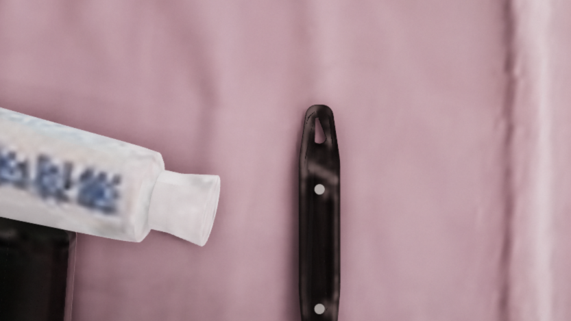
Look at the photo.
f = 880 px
Q1. What's the distance from my viewpoint to the black handled utensil at (327, 174)?
A1. 33.3cm, roughly.

Q2. How far into the scene is the white toothpaste tube at (76, 181), counting from the camera?
A2. I'd estimate 32.2cm.

Q3. distance the white toothpaste tube at (76, 181) and the black handled utensil at (327, 174)
A3. About 9.2cm, straight-line.

Q4. How far into the scene is the surface at (31, 119), counting from the camera?
A4. About 33.5cm.

